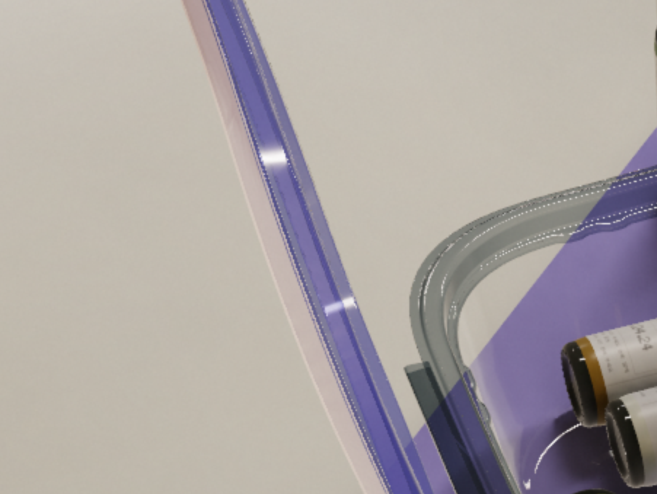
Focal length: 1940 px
Prompt: what is distance of the point at (x=331, y=475) to the camera
Answer in a sentence.
Response: The camera is 52.7 centimeters from the point at (x=331, y=475).

Prompt: Does the point at (x=294, y=483) lie beyond 36 centimeters of the camera?
Response: Yes.

Prompt: How far off is the point at (x=469, y=29) from whoever took this picture? Tell me briefly.
Response: Somewhere near 67.2 centimeters.

Prompt: How far back from the lens is the point at (x=82, y=133)? Answer in a sentence.
Response: Its depth is about 66.0 centimeters.

Prompt: is the point at (x=514, y=178) further away than 99 centimeters from cam
Response: No.

